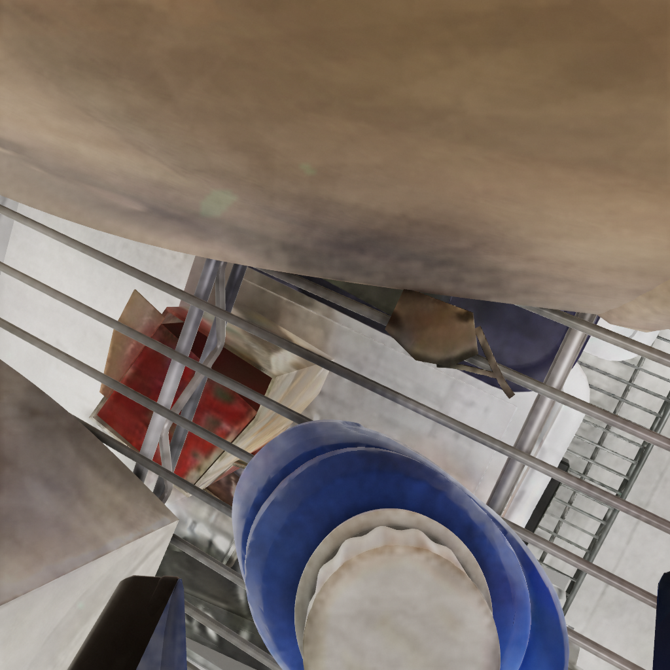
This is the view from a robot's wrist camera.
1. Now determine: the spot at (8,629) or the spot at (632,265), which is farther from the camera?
spot at (8,629)
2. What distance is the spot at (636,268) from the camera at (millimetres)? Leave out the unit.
78
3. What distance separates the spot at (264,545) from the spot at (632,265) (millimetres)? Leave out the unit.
64
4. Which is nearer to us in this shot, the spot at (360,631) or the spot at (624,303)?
spot at (360,631)
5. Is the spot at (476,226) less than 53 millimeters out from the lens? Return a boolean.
False
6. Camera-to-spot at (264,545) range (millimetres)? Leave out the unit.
91
